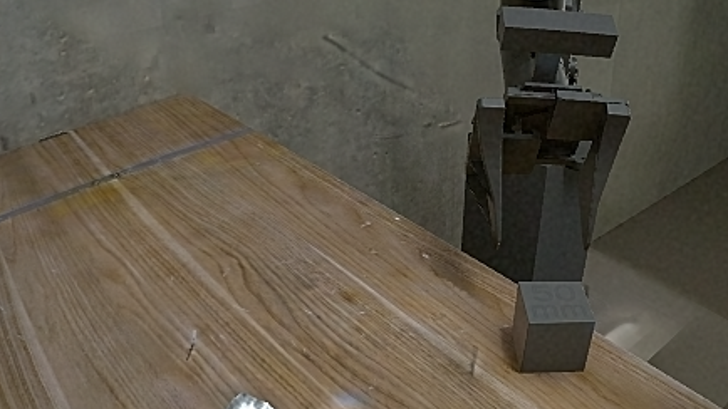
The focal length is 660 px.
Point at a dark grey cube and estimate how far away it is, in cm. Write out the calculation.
Position in the image: (557, 332)
Opposite edges: (553, 282), (553, 372)
Size in pixels = 372 − 282 = 90 px
Real size ≈ 7.1 cm
Distance = focal length × real size ÷ size in pixels = 660 × 7.1 ÷ 90 = 52.1 cm
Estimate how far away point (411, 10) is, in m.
1.29
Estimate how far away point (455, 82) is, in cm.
146.8
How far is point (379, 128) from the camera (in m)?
1.37
